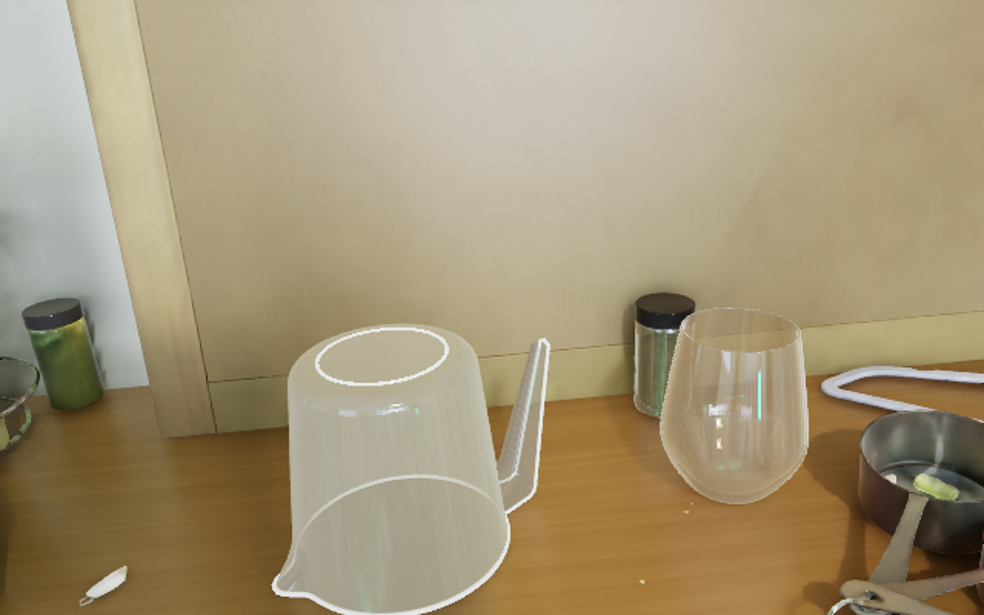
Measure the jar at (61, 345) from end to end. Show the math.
Real span ≈ 9.5 cm
Edges: (48, 299), (79, 408)
Span in pixels = √((79 - 48)² + (408 - 299)²) = 113 px
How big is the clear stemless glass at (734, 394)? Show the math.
Real span ≈ 12.2 cm
Edges: (734, 307), (734, 503)
Span in pixels = 503 - 307 = 196 px
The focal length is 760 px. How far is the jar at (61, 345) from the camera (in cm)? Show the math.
Depth = focal length · real span / span in pixels = 760 · 9.5 / 113 = 63.9 cm
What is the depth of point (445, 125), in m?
0.537
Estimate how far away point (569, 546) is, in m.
0.444
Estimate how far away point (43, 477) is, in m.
0.547
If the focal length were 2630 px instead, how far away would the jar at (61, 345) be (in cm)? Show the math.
Depth = focal length · real span / span in pixels = 2630 · 9.5 / 113 = 221.1 cm
